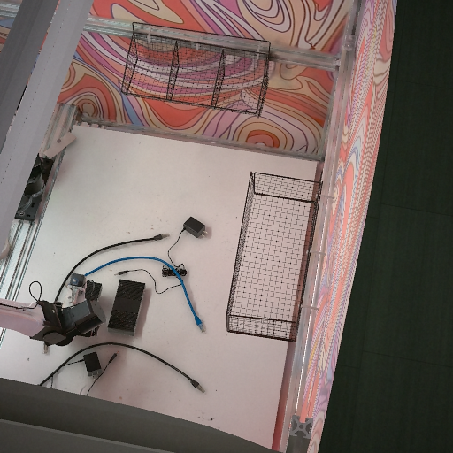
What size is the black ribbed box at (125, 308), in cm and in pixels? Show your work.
Physical size ≈ 14.2 cm
Edge pixels: (120, 334), (132, 281)
Size in the image = √((132 − 120)² + (334 − 281)²) = 54 px
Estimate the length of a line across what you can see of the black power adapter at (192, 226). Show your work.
Physical size ≈ 6.8 cm
Edge pixels: (184, 223), (207, 232)
Size in the image = √((207 − 184)² + (232 − 223)²) = 25 px
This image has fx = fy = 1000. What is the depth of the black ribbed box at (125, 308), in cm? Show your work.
Distance = focal length × physical size / size in the image = 1000 × 14.2 / 54 = 263.0 cm
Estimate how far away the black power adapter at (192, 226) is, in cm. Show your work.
Distance = focal length × physical size / size in the image = 1000 × 6.8 / 25 = 272.0 cm
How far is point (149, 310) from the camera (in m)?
2.540
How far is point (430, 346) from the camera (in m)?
3.356
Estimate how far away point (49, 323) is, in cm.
220.4
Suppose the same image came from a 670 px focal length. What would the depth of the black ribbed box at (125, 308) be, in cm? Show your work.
Distance = focal length × physical size / size in the image = 670 × 14.2 / 54 = 176.2 cm
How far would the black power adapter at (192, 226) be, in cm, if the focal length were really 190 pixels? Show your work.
Distance = focal length × physical size / size in the image = 190 × 6.8 / 25 = 51.7 cm
